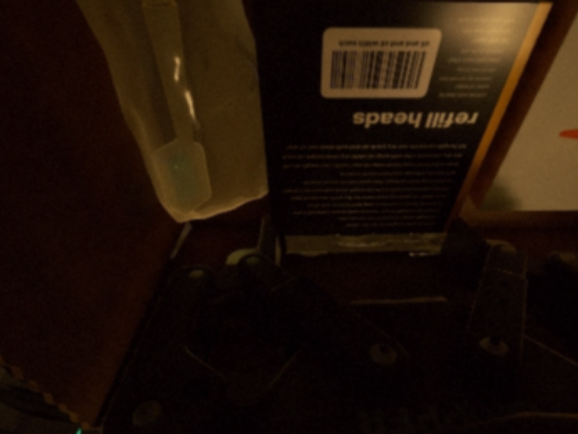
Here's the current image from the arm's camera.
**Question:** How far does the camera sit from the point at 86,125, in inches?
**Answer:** about 4.0 inches

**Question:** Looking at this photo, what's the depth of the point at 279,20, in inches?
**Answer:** about 3.6 inches

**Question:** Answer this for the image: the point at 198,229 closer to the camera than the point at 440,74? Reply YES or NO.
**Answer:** NO

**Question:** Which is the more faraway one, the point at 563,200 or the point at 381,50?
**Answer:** the point at 563,200

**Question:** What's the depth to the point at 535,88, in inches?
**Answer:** about 3.8 inches

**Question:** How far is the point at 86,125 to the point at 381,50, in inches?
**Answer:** about 3.5 inches

